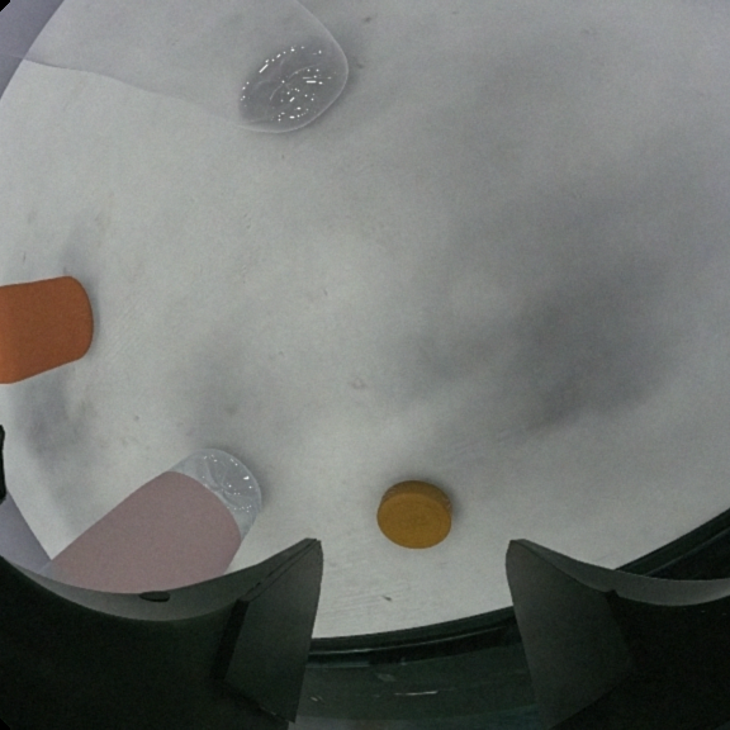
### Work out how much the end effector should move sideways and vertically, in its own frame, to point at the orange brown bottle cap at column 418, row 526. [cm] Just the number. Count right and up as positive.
[0.4, -5.5]

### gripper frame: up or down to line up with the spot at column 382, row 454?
down

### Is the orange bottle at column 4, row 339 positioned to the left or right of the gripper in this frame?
left

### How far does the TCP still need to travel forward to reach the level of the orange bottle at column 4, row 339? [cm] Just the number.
4.3

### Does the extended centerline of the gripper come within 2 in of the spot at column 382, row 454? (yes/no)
Yes

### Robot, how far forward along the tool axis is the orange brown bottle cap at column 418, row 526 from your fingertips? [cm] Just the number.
4.8

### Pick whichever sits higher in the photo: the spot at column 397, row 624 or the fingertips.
The fingertips

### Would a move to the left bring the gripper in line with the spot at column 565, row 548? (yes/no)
No

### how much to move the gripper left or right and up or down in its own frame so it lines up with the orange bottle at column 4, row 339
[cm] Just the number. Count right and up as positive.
[-23.2, 5.8]

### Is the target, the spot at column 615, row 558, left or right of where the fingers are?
right

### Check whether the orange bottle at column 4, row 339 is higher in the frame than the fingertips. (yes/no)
Yes

